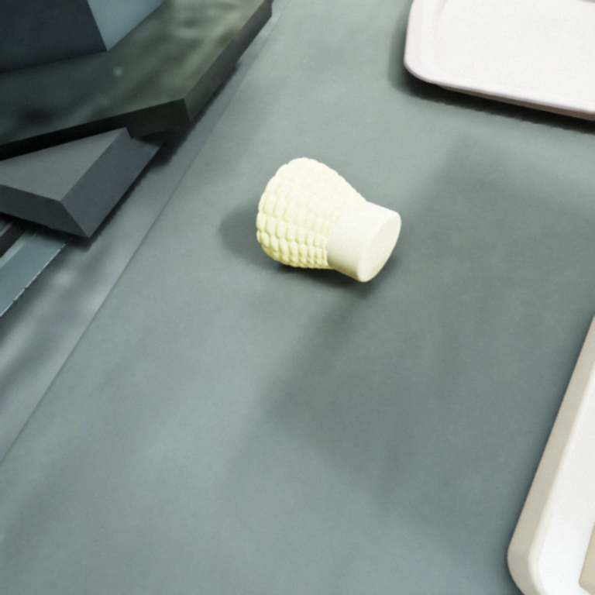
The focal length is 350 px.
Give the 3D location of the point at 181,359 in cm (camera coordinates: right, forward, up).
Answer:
(-3.7, 11.4, -2.0)

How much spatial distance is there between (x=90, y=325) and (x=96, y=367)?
0.61 inches

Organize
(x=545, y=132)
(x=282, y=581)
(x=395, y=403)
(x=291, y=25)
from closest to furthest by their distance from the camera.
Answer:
(x=282, y=581) → (x=395, y=403) → (x=545, y=132) → (x=291, y=25)

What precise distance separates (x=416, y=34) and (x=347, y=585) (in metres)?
0.24

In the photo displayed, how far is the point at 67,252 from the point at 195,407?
0.265ft

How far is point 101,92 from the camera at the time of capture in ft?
0.39

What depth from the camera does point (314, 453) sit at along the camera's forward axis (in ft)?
0.33

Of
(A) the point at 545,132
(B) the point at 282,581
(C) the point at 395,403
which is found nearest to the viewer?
(B) the point at 282,581

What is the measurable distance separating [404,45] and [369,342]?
19.2 centimetres

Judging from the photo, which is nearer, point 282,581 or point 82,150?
point 282,581

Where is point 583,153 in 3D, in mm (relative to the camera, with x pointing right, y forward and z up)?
(134, 167, 68)

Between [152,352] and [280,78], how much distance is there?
0.524 feet

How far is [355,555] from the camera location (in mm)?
90

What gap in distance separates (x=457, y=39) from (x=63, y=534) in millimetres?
288

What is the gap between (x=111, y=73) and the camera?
0.406 ft

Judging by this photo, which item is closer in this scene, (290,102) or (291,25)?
(290,102)

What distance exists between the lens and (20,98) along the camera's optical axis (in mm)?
115

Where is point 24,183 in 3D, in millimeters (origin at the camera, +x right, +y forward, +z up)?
(-80, 103, 33)

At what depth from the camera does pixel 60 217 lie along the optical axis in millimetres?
109

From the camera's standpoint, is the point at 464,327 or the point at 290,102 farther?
the point at 290,102

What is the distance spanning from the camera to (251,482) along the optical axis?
3.84 inches

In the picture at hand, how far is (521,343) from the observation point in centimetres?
11.9

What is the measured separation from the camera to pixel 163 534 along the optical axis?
91 millimetres
